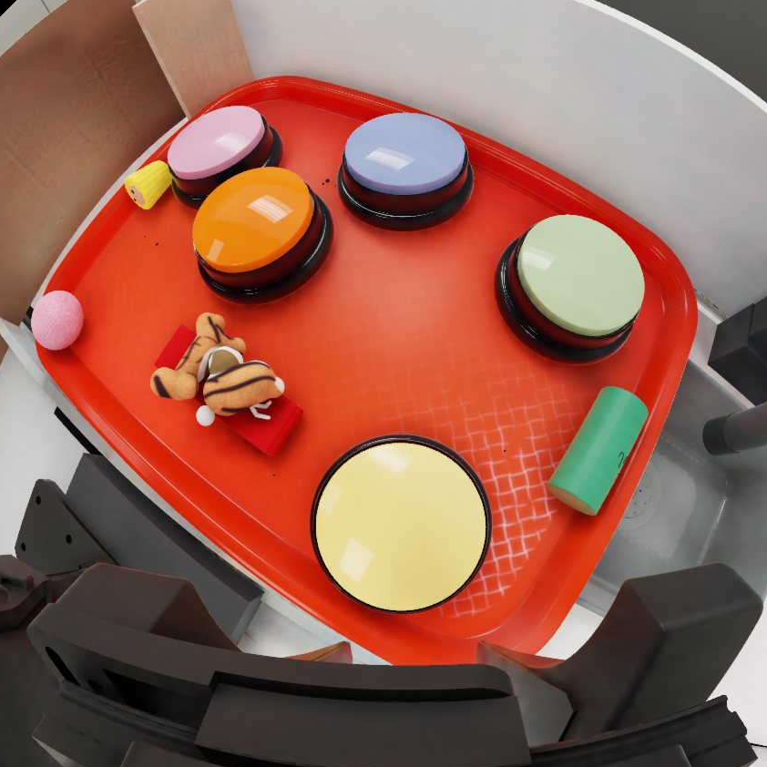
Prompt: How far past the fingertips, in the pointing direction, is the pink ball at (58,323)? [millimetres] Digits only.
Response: 87

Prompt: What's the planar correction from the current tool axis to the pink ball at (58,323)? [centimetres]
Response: 22.5 to the left, 13.1 up

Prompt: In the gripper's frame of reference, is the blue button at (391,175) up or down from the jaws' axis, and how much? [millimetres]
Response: 194 up

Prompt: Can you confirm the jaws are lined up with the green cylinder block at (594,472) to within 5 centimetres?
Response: No.

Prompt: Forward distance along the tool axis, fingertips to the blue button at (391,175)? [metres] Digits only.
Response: 0.118

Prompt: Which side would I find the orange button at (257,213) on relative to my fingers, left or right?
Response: left

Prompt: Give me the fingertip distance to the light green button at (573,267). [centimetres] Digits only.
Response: 18.7

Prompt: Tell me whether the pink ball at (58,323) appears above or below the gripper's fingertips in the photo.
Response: Above.

